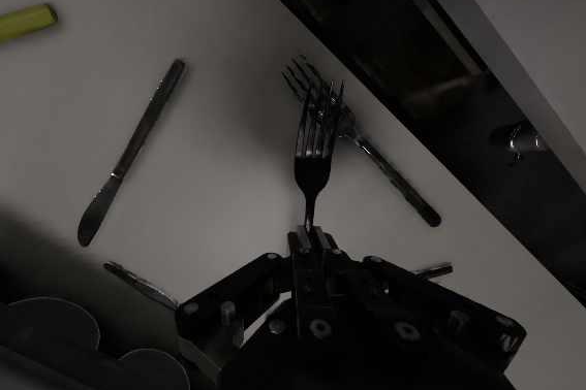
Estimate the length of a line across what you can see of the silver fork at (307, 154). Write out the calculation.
Actual size ~ 2.5 cm
Edge pixels: (294, 152), (331, 159)
Apparent size = sqrt((331 - 294)**2 + (159 - 152)**2) = 38 px
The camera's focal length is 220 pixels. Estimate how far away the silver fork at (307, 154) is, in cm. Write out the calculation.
Distance = focal length * actual size / apparent size = 220 * 2.5 / 38 = 14.5 cm
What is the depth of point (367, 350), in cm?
6.9
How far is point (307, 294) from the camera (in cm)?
8.3
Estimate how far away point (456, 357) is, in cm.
6.8
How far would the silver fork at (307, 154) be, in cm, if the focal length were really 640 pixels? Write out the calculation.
Distance = focal length * actual size / apparent size = 640 * 2.5 / 38 = 42.1 cm
